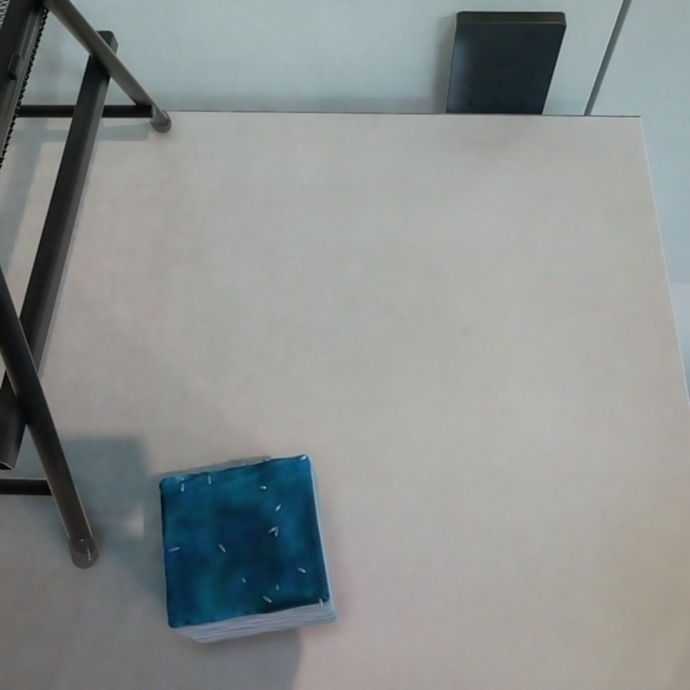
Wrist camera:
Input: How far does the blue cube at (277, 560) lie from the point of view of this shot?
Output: 0.274 m
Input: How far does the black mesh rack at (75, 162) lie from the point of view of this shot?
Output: 0.331 m
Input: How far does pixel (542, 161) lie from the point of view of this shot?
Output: 0.429 m
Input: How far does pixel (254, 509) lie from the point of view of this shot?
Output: 0.283 m
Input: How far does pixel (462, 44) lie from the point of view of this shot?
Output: 0.419 m
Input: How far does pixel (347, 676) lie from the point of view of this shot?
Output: 0.312 m
